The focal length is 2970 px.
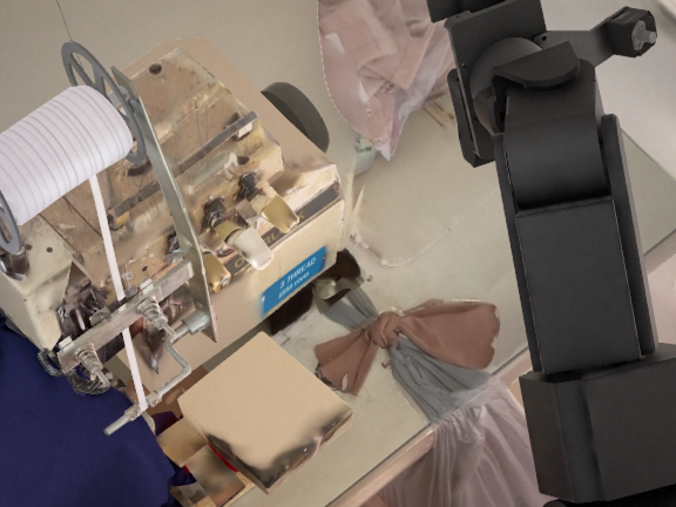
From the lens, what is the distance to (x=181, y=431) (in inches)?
78.98

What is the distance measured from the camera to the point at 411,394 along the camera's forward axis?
2037 millimetres

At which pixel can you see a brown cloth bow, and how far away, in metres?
(453,332), 2.053 metres

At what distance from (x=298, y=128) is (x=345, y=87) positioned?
10.1 centimetres

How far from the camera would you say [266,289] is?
202.5cm

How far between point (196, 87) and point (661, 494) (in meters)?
0.395

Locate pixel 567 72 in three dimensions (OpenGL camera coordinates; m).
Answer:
(0.144, 0.114, -1.873)

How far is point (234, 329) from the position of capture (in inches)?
79.90

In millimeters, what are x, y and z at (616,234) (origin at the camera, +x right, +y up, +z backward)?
(171, 12, -1827)

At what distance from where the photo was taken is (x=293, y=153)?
195.7cm

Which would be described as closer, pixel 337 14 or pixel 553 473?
pixel 553 473

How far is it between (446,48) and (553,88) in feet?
0.910

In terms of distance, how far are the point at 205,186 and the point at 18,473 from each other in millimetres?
222

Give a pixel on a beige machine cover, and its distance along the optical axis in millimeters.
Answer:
(257, 391), 1994 millimeters

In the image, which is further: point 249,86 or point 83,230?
point 249,86

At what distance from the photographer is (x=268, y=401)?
1987mm

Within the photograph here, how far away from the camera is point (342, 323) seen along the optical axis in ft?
6.771

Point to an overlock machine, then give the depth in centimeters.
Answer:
[27, 230], 186.3 centimeters

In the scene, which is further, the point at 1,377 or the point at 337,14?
the point at 337,14

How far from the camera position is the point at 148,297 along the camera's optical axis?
180.8cm
